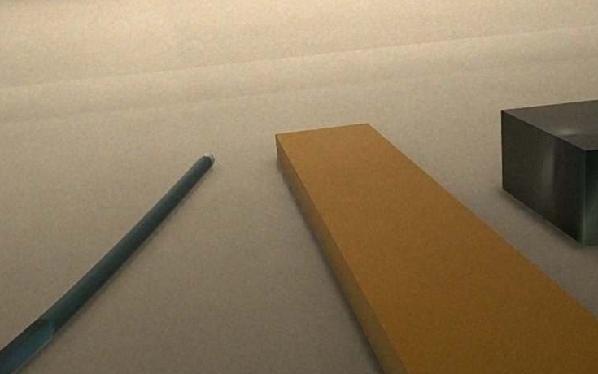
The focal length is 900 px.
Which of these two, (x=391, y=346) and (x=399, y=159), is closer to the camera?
(x=391, y=346)

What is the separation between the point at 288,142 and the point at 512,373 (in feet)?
0.742

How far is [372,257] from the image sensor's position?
0.243m

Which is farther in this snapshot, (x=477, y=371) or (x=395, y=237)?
(x=395, y=237)

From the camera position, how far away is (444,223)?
0.871 feet

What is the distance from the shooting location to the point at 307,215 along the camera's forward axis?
1.045 ft

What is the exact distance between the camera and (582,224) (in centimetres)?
27.1

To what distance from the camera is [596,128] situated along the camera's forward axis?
0.946 feet

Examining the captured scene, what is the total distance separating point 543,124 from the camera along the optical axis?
29.9 centimetres

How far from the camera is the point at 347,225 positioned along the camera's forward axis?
272mm

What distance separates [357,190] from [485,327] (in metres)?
0.118

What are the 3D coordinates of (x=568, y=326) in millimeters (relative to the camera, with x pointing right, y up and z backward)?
(57, -30, -192)

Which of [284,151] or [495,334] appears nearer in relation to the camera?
[495,334]

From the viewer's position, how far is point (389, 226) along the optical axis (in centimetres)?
26.8

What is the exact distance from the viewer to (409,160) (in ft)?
1.120

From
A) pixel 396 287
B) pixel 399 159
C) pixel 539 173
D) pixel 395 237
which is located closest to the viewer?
pixel 396 287

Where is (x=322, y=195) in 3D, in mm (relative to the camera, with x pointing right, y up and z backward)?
(8, -3, -305)

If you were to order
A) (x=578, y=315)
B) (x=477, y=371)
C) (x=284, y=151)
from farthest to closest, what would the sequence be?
1. (x=284, y=151)
2. (x=578, y=315)
3. (x=477, y=371)

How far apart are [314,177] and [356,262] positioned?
9.2 centimetres

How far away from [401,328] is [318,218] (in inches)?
3.76

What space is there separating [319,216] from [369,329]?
0.247 feet

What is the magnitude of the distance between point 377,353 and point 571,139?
0.107 m

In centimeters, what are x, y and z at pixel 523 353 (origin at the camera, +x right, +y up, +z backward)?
(4.5, -3.4, -18.2)
